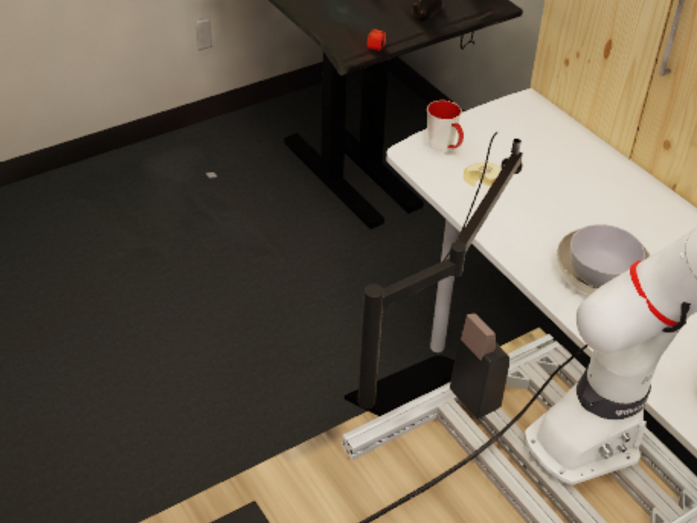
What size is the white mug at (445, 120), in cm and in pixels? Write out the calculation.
Actual size ~ 12.8 cm
Edge pixels: (445, 101), (445, 150)
Apparent size = 150 - 101 = 49 px
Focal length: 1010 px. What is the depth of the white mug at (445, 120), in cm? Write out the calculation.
Depth = focal length * actual size / apparent size = 1010 * 12.8 / 49 = 263.8 cm
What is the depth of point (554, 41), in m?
2.726
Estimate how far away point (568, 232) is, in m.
2.436
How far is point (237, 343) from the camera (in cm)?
308.7
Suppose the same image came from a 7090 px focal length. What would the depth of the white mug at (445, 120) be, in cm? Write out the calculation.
Depth = focal length * actual size / apparent size = 7090 * 12.8 / 49 = 1852.1 cm
